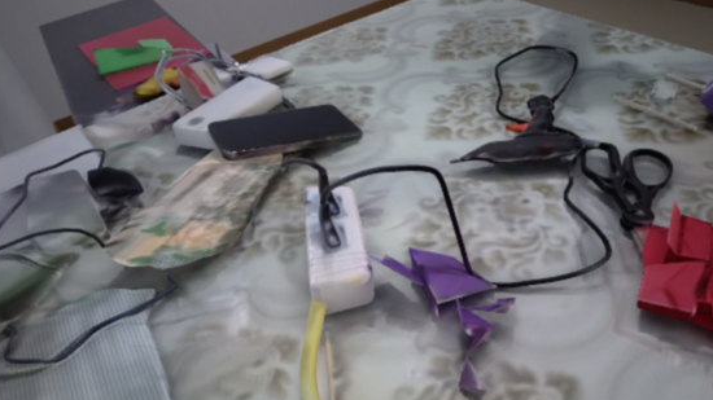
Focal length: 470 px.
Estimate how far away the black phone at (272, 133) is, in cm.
58.2
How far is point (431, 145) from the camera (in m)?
0.557
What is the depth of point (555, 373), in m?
0.341
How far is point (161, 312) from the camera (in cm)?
43.1
